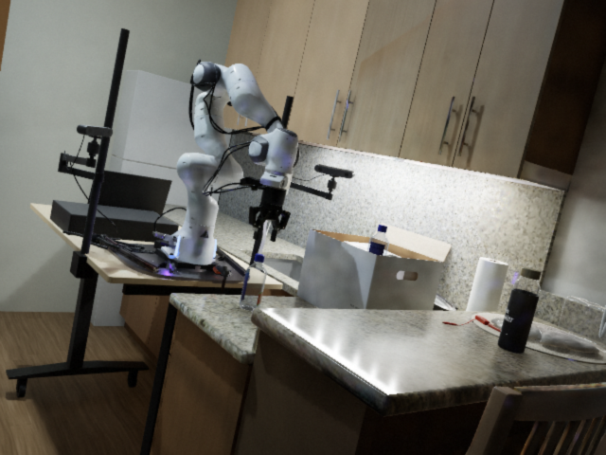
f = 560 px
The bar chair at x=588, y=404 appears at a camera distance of 1.01 m.
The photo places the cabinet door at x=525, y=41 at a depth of 1.89 m.
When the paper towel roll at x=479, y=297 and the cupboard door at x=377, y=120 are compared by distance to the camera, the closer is the paper towel roll.
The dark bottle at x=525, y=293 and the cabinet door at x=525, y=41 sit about 0.91 m from each other.
